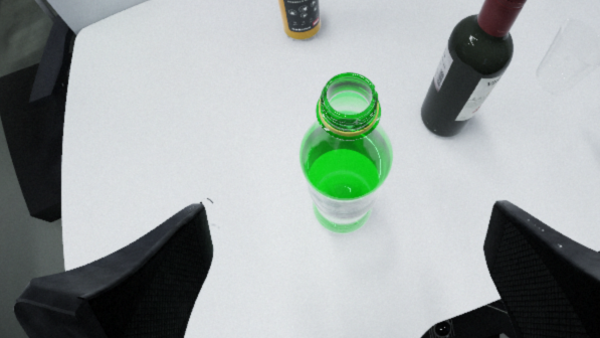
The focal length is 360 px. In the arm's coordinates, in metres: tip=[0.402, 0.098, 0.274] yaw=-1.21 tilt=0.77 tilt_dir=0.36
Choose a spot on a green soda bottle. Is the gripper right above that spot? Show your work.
Green soda bottle: pixel (354, 173)
Where the gripper would land: (341, 266)
Offset right in the image ~ 0.006 m
Offset up in the image ~ 0.045 m
Image right, in the arm's axes = (cos(yaw), sin(yaw)) = (cos(-1.21), sin(-1.21)) = (0.353, -0.936)
Image up, in the arm's axes = (-sin(yaw), cos(yaw)) = (0.936, 0.353)
Move = offset right * image right + offset up * image up = 0.006 * (0.353, -0.936) + 0.045 * (0.936, 0.353) = (0.044, 0.010) m
Target = tip + move = (0.402, 0.098) + (0.044, 0.010) = (0.446, 0.108) m
Length of the move = sqrt(0.044**2 + 0.010**2) = 0.045 m
Lined up (within 0.02 m)? 0.045 >= 0.02, so no
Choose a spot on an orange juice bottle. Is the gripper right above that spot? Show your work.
Orange juice bottle: pixel (302, 0)
Where the gripper would land: (341, 266)
Offset right in the image ~ -0.046 m
Offset up in the image ~ 0.296 m
Image right, in the arm's axes = (cos(yaw), sin(yaw)) = (cos(-1.21), sin(-1.21)) = (0.353, -0.936)
Image up, in the arm's axes = (-sin(yaw), cos(yaw)) = (0.936, 0.353)
Move = offset right * image right + offset up * image up = -0.046 * (0.353, -0.936) + 0.296 * (0.936, 0.353) = (0.261, 0.148) m
Target = tip + move = (0.402, 0.098) + (0.261, 0.148) = (0.663, 0.246) m
Length of the move = sqrt(0.261**2 + 0.148**2) = 0.300 m
Lined up (within 0.02 m)? 0.300 >= 0.02, so no
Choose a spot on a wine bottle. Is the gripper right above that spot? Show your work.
Wine bottle: pixel (470, 63)
Where the gripper would land: (341, 266)
Offset right in the image ~ 0.110 m
Offset up in the image ~ 0.155 m
Image right, in the arm's axes = (cos(yaw), sin(yaw)) = (cos(-1.21), sin(-1.21)) = (0.353, -0.936)
Image up, in the arm's axes = (-sin(yaw), cos(yaw)) = (0.936, 0.353)
Move = offset right * image right + offset up * image up = 0.110 * (0.353, -0.936) + 0.155 * (0.936, 0.353) = (0.184, -0.048) m
Target = tip + move = (0.402, 0.098) + (0.184, -0.048) = (0.586, 0.050) m
Length of the move = sqrt(0.184**2 + (-0.048)**2) = 0.190 m
Lined up (within 0.02 m)? 0.190 >= 0.02, so no
